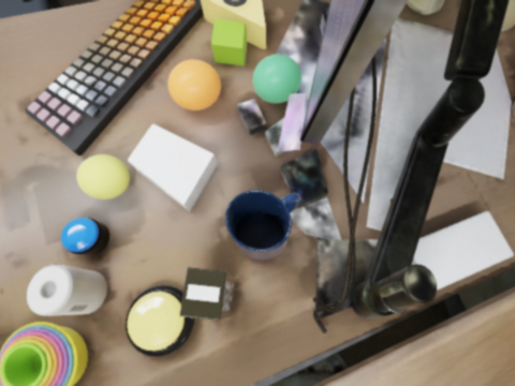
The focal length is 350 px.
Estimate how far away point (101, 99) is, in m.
0.546
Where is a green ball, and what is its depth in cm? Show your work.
Position in the image: (282, 83)
Opposite edges: (259, 96), (294, 61)
Size in the image = sqrt((294 - 259)**2 + (96 - 61)**2) = 49 px
True size ~ 7.7 cm
Depth = focal length * true size / size in the image = 350 * 7.7 / 49 = 55.0 cm
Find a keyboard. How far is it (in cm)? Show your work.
Position in the image: (89, 103)
Opposite edges: (94, 40), (143, 83)
Size in the image = sqrt((143 - 94)**2 + (83 - 40)**2) = 65 px
True size ~ 10.8 cm
Depth = focal length * true size / size in the image = 350 * 10.8 / 65 = 58.2 cm
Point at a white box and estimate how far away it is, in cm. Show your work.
Position in the image: (184, 184)
Opposite edges: (137, 145), (205, 185)
Size in the image = sqrt((205 - 137)**2 + (185 - 145)**2) = 79 px
True size ~ 11.3 cm
Depth = focal length * true size / size in the image = 350 * 11.3 / 79 = 50.1 cm
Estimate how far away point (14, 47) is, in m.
0.590
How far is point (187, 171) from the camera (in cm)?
50.7
